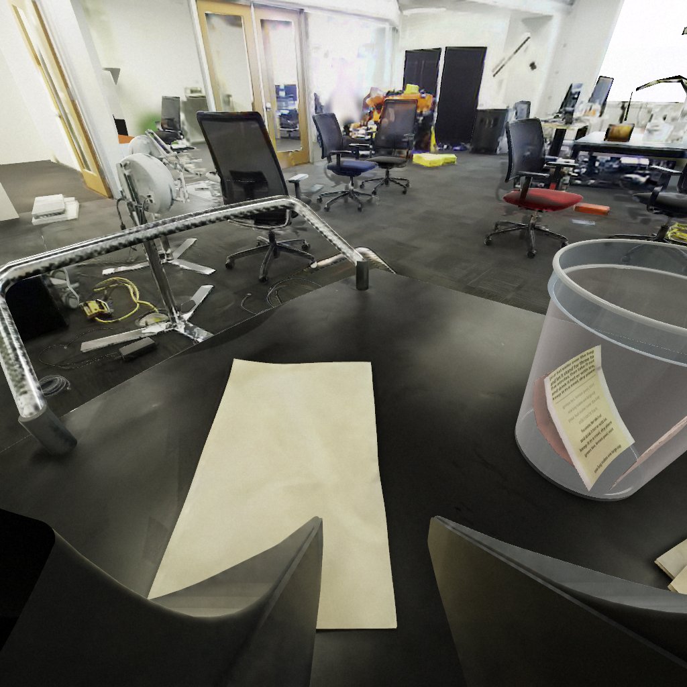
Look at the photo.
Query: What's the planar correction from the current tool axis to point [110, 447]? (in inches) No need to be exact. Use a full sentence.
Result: The sideways and vertical offset from the gripper's axis to point [110, 447] is 6 inches left and 2 inches down.
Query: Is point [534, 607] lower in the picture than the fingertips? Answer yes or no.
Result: Yes.
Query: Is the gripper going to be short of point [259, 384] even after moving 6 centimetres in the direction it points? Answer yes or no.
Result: yes
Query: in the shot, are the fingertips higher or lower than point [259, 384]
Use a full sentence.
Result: In the shot, the fingertips appear lower than point [259, 384].
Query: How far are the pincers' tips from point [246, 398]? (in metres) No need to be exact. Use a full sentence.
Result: Point [246, 398] lies roughly 0.16 metres from the fingertips.
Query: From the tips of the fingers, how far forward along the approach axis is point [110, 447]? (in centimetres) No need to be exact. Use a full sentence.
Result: In the pointing direction, the distance still to close between the jaws and point [110, 447] is 10 centimetres.
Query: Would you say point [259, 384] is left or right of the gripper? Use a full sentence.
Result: Point [259, 384] is positioned to the gripper's left.
